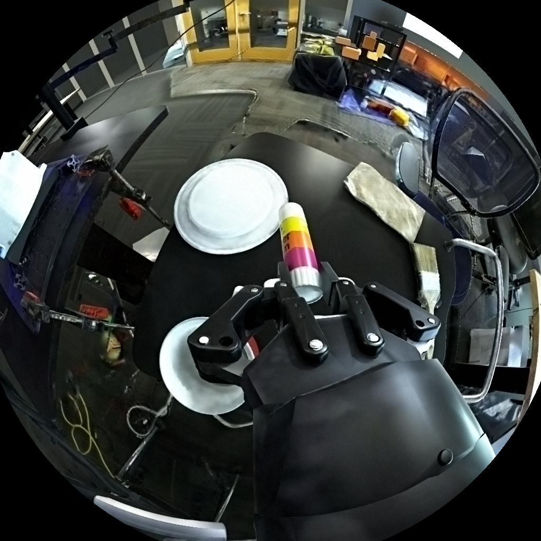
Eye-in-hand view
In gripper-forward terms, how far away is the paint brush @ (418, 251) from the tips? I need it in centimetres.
10.2

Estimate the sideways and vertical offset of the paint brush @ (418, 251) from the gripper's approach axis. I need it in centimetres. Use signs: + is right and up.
(23.1, -1.4)

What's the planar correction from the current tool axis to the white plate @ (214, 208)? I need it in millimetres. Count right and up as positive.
(-107, 37)

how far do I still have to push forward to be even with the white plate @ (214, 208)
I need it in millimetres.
157

